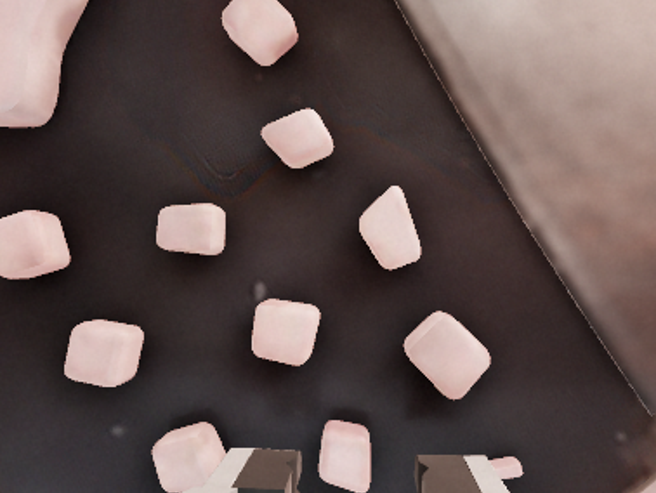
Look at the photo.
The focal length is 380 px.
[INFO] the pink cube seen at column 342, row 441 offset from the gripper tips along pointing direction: 0.015 meters
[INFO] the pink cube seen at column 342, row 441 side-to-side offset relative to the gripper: 0.004 meters left
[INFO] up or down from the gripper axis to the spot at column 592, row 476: down
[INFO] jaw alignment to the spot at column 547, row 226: 0.054 meters right and 0.059 meters up
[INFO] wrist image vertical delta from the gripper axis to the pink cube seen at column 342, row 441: 0.002 meters up
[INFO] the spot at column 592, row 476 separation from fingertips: 0.072 meters
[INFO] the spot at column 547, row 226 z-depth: 0.110 meters
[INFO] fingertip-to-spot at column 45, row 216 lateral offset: 0.087 meters left
